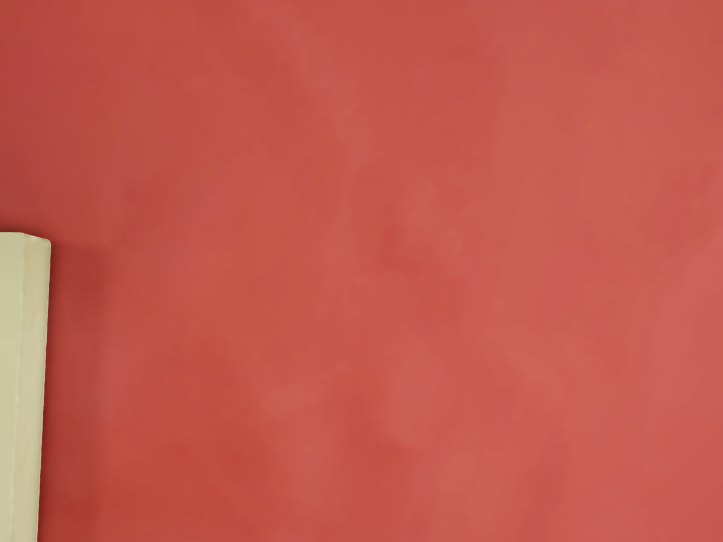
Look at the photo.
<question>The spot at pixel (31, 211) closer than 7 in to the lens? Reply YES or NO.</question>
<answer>NO</answer>
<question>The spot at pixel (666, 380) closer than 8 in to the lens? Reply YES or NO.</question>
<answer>NO</answer>
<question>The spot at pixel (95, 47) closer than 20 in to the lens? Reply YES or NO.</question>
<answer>YES</answer>
